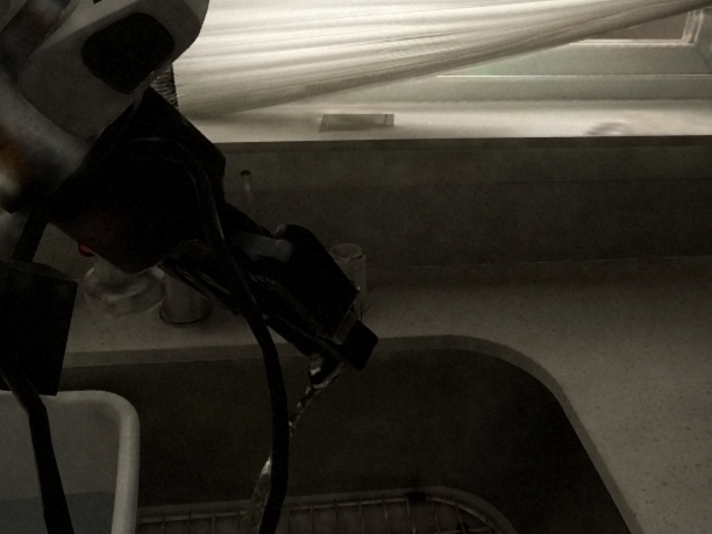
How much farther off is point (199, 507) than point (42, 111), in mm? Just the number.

536

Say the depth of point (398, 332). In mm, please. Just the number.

723

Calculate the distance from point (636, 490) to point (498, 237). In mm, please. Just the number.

344

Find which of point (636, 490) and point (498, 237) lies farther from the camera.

point (498, 237)

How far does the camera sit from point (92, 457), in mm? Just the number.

699

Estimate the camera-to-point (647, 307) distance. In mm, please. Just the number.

773

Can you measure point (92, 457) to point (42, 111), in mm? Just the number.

527

